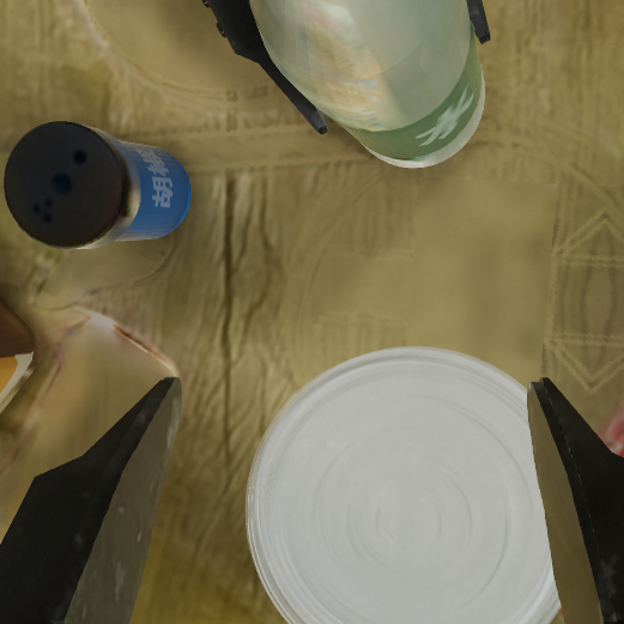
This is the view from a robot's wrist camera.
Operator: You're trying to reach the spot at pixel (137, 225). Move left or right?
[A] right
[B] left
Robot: B
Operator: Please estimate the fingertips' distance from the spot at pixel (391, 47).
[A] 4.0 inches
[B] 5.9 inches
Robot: A
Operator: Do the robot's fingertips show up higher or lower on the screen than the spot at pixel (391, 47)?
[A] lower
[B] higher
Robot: A
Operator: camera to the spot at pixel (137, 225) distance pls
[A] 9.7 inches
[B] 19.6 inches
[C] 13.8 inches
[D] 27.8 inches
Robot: C
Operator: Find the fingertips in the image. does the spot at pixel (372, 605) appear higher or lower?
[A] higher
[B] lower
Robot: B
